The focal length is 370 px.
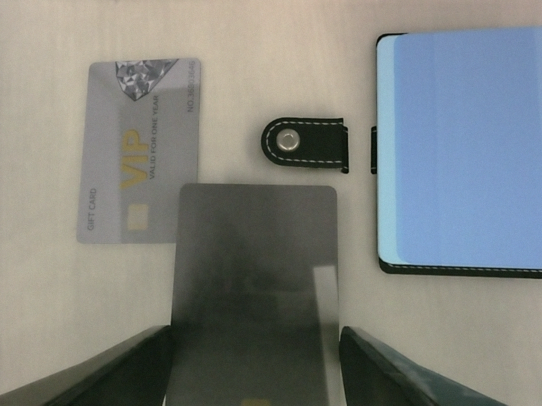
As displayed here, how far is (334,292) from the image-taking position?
0.399ft

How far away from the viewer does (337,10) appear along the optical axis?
0.562 feet

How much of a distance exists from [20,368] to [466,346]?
0.609ft

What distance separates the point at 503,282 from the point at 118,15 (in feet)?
0.687

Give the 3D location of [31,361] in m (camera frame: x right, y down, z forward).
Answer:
(-0.103, 0.069, 0.161)

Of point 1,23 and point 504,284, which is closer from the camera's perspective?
point 504,284

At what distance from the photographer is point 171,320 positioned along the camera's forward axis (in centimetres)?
12.0

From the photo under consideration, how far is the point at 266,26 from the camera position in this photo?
0.174 metres

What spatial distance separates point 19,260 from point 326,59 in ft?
0.542

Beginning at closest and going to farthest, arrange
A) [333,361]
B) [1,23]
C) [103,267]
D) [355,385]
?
1. [355,385]
2. [333,361]
3. [103,267]
4. [1,23]

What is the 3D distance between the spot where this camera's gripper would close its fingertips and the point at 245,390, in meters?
0.023

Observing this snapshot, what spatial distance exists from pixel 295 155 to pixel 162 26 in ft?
0.308

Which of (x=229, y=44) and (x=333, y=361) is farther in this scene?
(x=229, y=44)

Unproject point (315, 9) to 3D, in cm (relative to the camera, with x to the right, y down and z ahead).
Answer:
(2.0, -8.9, 17.3)

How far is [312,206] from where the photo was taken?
12.7cm

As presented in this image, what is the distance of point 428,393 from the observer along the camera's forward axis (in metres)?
0.062

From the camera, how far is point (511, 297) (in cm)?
14.7

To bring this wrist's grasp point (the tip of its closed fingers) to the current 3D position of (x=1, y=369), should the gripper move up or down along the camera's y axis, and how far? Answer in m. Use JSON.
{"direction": "down", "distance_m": 0.036}

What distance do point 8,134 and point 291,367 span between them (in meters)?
0.168

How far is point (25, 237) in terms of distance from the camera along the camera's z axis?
0.556 ft

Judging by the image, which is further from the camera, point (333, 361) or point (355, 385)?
point (333, 361)

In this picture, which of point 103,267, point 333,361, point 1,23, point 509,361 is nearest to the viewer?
point 333,361

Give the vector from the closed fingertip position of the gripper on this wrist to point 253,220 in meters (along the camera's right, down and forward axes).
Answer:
(0.000, -0.030, 0.013)

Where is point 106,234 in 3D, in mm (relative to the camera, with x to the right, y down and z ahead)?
(-73, 14, 164)

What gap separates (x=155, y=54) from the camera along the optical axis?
0.177m

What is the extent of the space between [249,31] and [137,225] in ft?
0.336

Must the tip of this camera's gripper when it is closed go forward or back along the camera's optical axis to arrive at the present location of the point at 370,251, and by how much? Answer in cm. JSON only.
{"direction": "forward", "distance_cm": 4.2}
